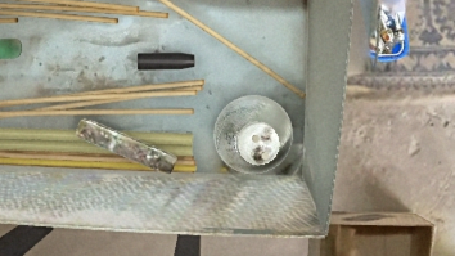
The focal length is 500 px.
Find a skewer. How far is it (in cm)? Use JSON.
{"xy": [82, 8], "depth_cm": 28.7}
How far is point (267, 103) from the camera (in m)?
0.285
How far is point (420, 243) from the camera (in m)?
1.365
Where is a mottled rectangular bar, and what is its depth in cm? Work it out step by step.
Pixel: (134, 152)
Endpoints: (78, 126), (174, 166)
Apparent size = sqrt((174 - 78)**2 + (166 - 126)**2) = 104 px
Actual size ~ 6.2 cm
Distance = focal length * actual size / apparent size = 500 * 6.2 / 104 = 29.8 cm
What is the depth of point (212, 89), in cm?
29.8
